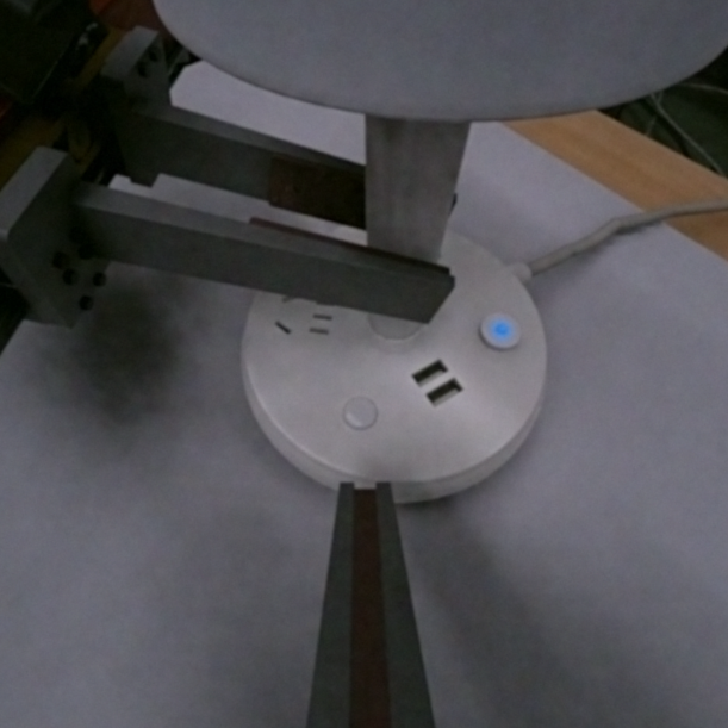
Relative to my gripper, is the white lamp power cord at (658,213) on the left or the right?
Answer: Right
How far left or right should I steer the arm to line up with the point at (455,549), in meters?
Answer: Right 0.032 meters
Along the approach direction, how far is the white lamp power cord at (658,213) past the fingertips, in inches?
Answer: Around 5.9 inches
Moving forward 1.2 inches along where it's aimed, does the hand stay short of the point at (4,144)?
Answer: No
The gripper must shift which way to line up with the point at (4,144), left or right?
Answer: Left
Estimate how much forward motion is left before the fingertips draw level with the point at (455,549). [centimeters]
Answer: Around 3.8 centimeters
